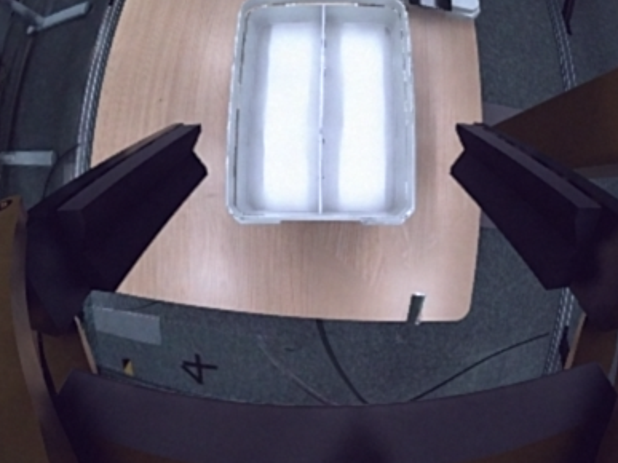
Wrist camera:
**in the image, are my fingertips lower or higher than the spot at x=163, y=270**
higher

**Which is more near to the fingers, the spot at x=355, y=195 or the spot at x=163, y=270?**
spot at x=355, y=195

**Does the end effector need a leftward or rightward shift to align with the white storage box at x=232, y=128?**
left

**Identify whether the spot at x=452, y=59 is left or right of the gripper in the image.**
right

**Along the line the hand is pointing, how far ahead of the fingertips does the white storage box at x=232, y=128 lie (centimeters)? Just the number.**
15.0

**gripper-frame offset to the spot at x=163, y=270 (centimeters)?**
left by 23.6; down by 23.7; forward by 19.9

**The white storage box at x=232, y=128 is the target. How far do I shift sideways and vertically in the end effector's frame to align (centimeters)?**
left by 8.6; down by 3.0

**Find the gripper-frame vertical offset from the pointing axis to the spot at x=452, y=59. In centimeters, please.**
up by 3.9

